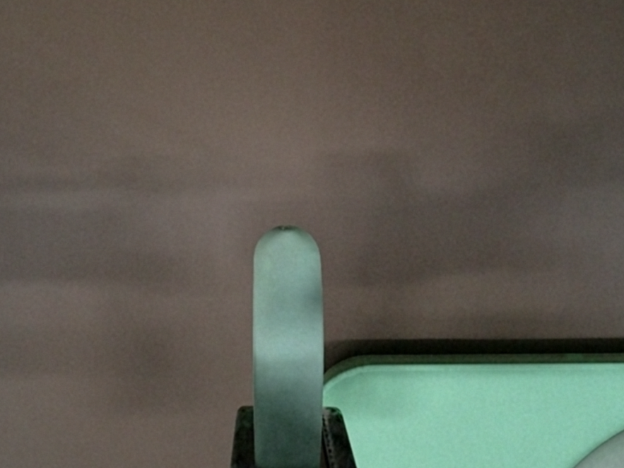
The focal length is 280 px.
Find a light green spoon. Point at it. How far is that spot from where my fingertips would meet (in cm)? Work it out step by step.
Where the fingertips would meet: at (283, 431), depth ≈ 7.9 cm
Light green spoon: at (275, 290), depth ≈ 6.2 cm
Ahead = object depth − fingertip depth = 6.2 − 7.9 = -1.7 cm
Right of the fingertips ≈ -0.2 cm
Down from the fingertips ≈ -4.5 cm
Straight-line distance = √(ahead² + right² + down²) = √((-1.7)² + (-0.2)² + (-4.5)²) = 4.8 cm
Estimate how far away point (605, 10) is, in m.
0.13
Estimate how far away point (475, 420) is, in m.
0.16
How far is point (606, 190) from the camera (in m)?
0.14
